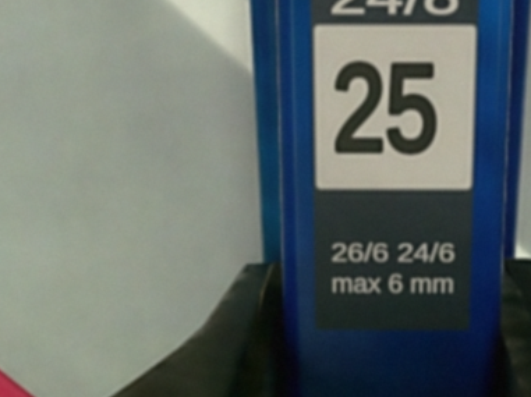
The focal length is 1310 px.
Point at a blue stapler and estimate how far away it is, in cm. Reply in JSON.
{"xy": [397, 119], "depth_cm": 13.4}
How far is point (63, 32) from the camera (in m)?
0.216
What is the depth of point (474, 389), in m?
0.145
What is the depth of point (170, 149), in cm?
22.5
